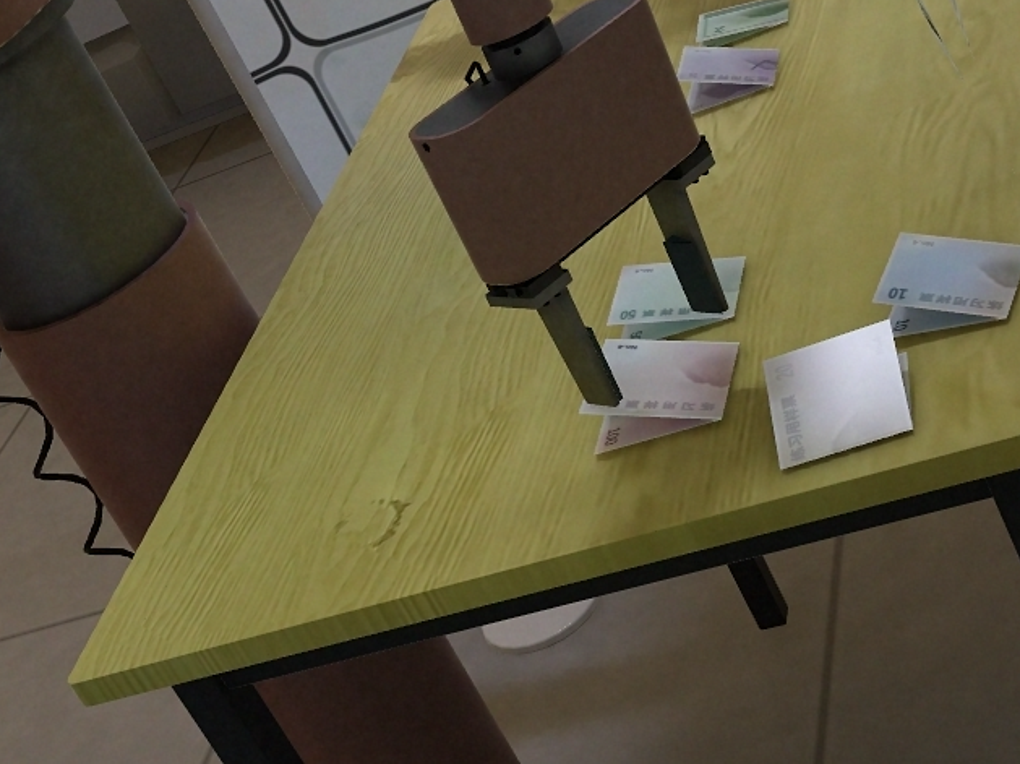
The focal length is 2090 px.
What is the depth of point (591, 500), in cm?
108.4
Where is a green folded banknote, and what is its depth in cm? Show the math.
Location: (738, 26)
Edges: (697, 33), (787, 10)
Apparent span = √((787 − 697)² + (33 − 10)²) = 93 px
Real span ≈ 6.7 cm
Distance from the camera = focal length × real span / apparent span = 2090 × 6.7 / 93 = 150.6 cm
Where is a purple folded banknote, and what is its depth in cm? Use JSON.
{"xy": [707, 88], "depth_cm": 147.0}
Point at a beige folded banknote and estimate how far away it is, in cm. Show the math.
Location: (868, 372)
Edges: (772, 414), (908, 371)
Apparent span = √((908 − 772)² + (414 − 371)²) = 143 px
Real span ≈ 7.1 cm
Distance from the camera = focal length × real span / apparent span = 2090 × 7.1 / 143 = 103.8 cm
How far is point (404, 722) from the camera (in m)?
1.652
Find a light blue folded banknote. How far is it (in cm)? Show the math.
Location: (970, 273)
Edges: (879, 282), (1013, 296)
Apparent span = √((1013 − 879)² + (296 − 282)²) = 135 px
Real span ≈ 6.7 cm
Distance from the camera = focal length × real span / apparent span = 2090 × 6.7 / 135 = 103.7 cm
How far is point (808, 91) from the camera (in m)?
1.390
